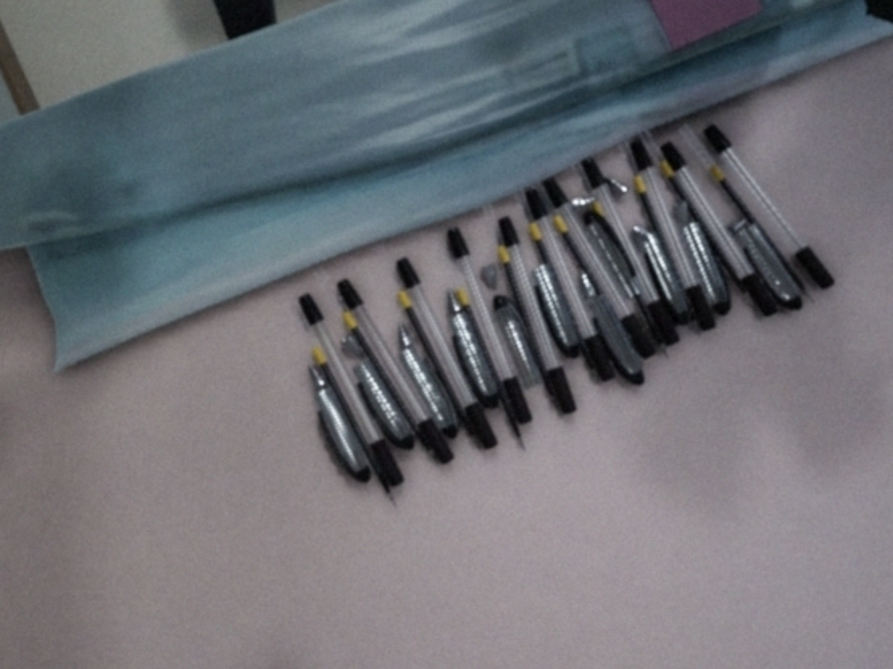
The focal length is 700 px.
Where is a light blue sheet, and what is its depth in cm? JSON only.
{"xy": [142, 184], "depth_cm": 37.9}
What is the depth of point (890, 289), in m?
0.444
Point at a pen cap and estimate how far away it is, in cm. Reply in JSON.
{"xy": [555, 315], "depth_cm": 41.8}
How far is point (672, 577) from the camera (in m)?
0.421
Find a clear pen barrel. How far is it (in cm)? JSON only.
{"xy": [780, 220], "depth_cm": 43.3}
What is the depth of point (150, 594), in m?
0.403
